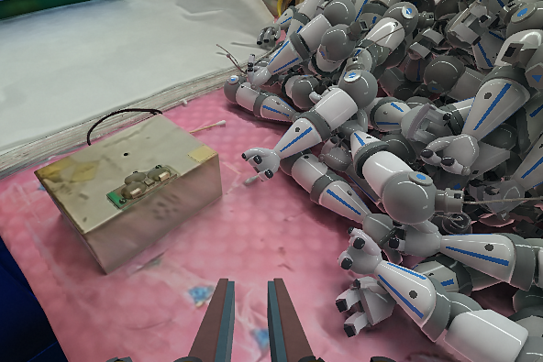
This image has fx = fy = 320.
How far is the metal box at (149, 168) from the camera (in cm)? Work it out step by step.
Real size ~ 12.4 cm
Opposite edges: (69, 223), (195, 137)
Size in pixels = sqrt((195 - 69)**2 + (223 - 137)**2) = 153 px
Distance from the camera = focal length * real size / size in pixels = 320 * 12.4 / 153 = 25.9 cm
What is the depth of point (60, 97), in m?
0.410
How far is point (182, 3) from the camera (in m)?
0.689
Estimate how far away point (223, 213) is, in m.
0.299
